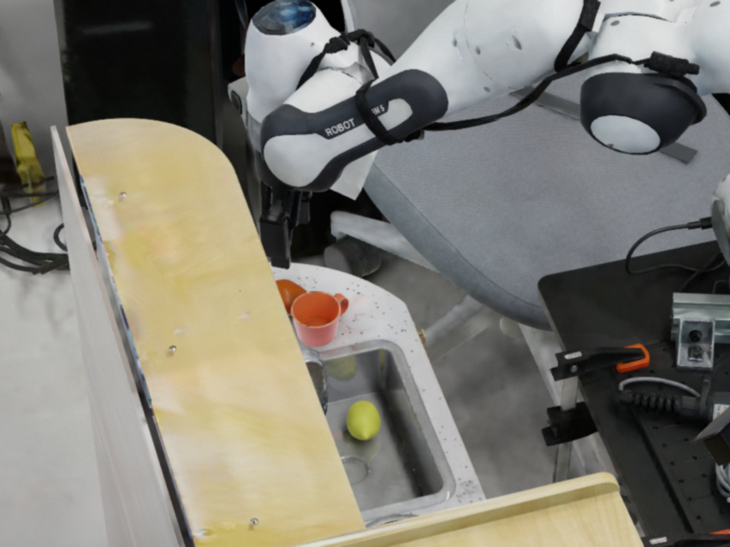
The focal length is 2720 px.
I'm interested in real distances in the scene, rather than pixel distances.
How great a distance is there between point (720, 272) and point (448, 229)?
47.9 cm

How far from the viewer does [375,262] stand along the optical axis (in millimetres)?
3969

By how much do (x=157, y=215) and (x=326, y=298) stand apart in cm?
48.3

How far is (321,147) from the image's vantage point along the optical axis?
278.6cm

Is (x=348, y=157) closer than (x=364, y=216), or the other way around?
(x=348, y=157)

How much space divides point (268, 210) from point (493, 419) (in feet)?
2.90

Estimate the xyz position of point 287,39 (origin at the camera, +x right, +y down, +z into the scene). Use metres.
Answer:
(-0.081, -0.245, 2.850)

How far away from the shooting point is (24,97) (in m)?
4.28

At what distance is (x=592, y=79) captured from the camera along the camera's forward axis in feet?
8.47

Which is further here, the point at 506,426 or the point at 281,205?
the point at 506,426

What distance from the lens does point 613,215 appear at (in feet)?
11.25

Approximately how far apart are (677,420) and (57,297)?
1361mm

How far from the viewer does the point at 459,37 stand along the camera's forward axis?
104.93 inches

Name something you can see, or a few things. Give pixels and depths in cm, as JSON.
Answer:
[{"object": "yellow lemon", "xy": [370, 422], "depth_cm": 312.2}, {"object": "enabling switch", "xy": [710, 409], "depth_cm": 283.5}, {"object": "orange cup", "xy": [305, 309], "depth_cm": 317.2}]

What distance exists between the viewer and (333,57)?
2856 millimetres

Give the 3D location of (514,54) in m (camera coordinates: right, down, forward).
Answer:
(0.144, -0.212, 2.624)

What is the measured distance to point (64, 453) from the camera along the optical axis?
377.9 centimetres

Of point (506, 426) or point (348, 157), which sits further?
point (506, 426)
